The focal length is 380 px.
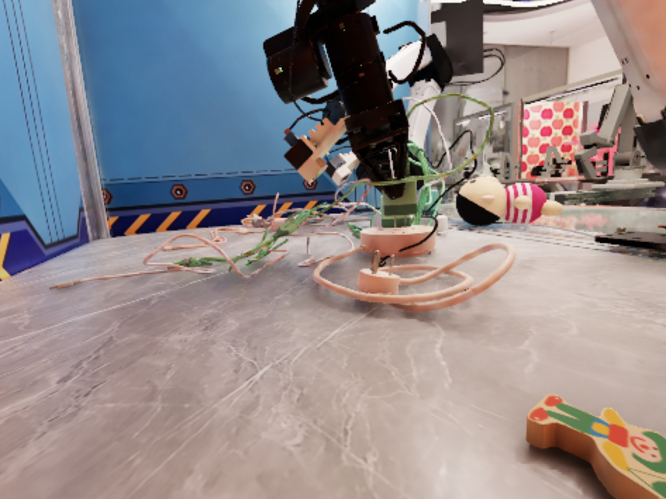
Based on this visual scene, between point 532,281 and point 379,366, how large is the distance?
8.31 inches

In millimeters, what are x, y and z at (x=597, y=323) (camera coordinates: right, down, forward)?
(165, 47, 241)

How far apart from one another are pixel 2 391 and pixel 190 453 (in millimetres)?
126

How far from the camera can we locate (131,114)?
101.6cm

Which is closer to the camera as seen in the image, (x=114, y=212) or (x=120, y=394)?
(x=120, y=394)

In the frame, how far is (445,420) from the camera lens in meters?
0.151

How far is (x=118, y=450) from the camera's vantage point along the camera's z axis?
138 millimetres

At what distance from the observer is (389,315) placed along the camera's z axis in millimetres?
272

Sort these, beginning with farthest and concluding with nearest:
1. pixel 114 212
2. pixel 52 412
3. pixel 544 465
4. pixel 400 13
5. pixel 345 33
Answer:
1. pixel 400 13
2. pixel 114 212
3. pixel 345 33
4. pixel 52 412
5. pixel 544 465

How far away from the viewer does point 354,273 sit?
40.5 cm

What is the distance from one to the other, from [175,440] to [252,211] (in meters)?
1.044

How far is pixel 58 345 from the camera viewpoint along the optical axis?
0.798 feet

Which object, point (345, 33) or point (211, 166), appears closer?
point (345, 33)

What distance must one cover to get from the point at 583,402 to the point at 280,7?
1236 millimetres

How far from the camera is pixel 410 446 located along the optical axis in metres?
0.137

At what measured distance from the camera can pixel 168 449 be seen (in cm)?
13.8

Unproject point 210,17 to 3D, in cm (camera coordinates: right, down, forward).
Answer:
(-34.0, -63.6, 104.2)

